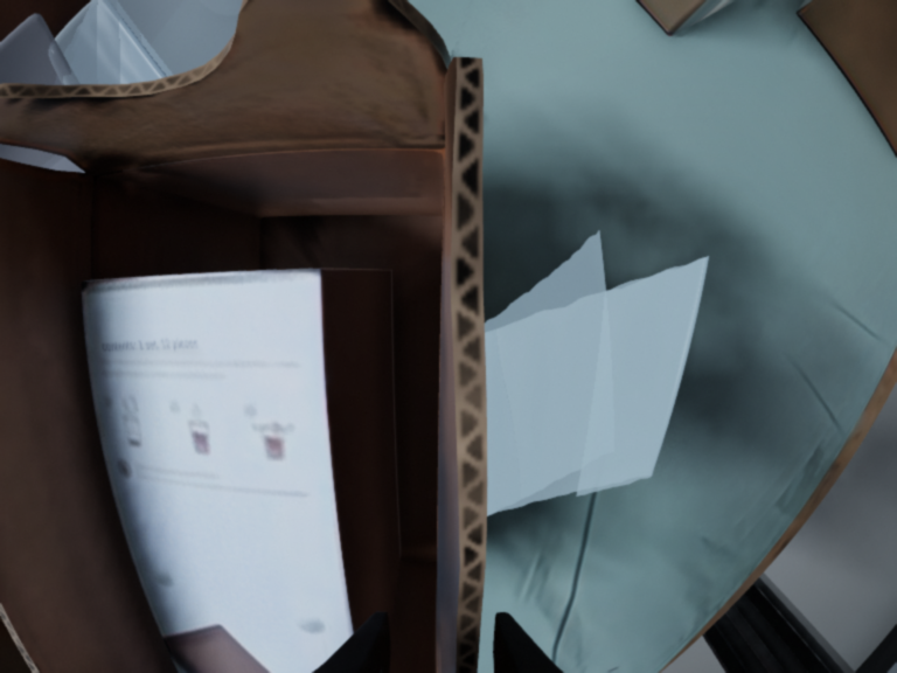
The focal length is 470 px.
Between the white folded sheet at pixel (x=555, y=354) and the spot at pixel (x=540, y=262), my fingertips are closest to the white folded sheet at pixel (x=555, y=354).
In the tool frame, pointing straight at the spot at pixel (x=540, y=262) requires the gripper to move up.
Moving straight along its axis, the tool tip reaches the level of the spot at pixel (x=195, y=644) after 11 mm.
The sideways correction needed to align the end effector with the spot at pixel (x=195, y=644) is 81 mm to the left.
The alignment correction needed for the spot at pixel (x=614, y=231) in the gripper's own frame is 93 mm to the right and 108 mm up.
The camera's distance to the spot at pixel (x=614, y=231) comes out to 240 mm.
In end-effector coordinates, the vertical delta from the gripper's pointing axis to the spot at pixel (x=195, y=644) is 31 mm down.
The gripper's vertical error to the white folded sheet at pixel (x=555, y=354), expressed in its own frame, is 42 mm up.
